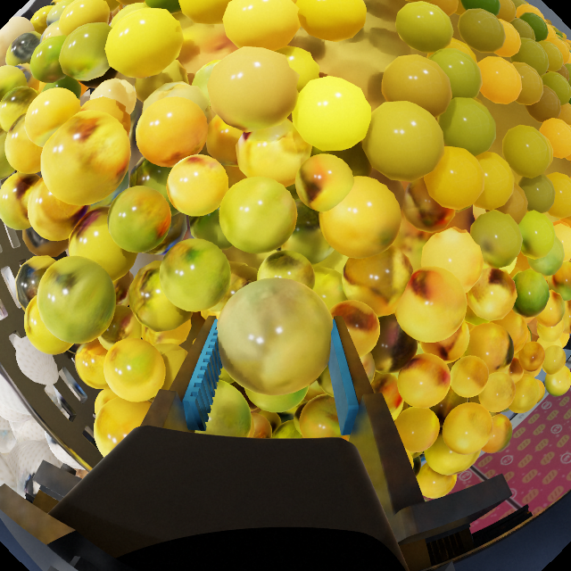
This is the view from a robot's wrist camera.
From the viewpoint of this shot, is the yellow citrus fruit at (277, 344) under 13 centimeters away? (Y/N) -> Y
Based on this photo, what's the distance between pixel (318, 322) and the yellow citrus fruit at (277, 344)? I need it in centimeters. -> 2 centimeters
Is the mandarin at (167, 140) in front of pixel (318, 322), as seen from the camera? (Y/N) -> N
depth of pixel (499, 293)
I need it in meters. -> 0.18 meters
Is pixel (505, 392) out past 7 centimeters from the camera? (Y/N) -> Y
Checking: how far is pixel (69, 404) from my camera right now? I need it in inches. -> 6 inches
